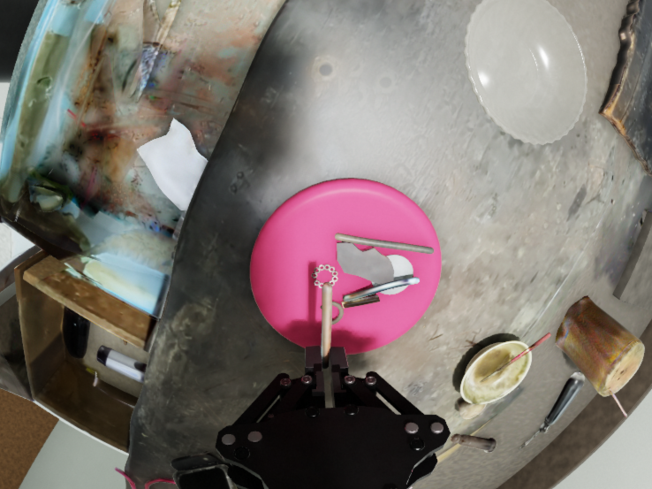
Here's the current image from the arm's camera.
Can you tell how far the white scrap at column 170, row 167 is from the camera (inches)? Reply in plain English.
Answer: The depth is 10 in.
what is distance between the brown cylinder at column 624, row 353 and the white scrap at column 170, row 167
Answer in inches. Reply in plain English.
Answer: It comes to 16 in.
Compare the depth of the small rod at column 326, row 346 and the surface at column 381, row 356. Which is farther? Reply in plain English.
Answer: The farther one is the surface at column 381, row 356.
